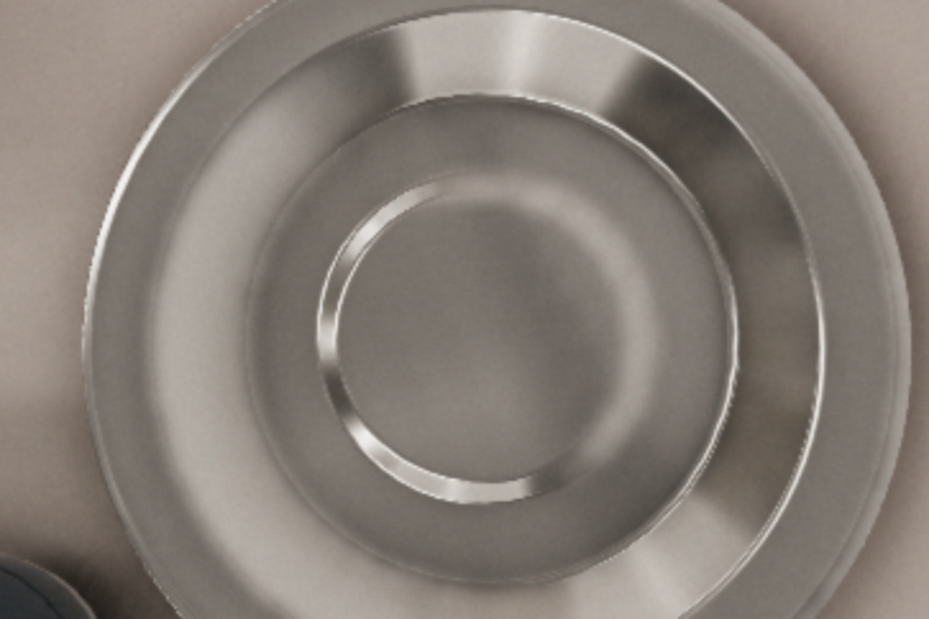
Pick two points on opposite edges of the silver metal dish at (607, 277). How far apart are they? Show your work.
Physical span ≈ 13.6 cm
Edges: (81, 350), (910, 350)
Span in the image = 910 - 81 = 829 px
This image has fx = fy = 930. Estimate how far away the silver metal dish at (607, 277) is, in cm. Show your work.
Distance = focal length · physical span / span in the image = 930 · 13.6 / 829 = 15.3 cm
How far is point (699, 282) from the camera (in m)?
0.165
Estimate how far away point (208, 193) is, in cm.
16.5
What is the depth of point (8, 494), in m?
0.176
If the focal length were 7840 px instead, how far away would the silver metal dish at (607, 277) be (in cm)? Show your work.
Distance = focal length · physical span / span in the image = 7840 · 13.6 / 829 = 128.6 cm
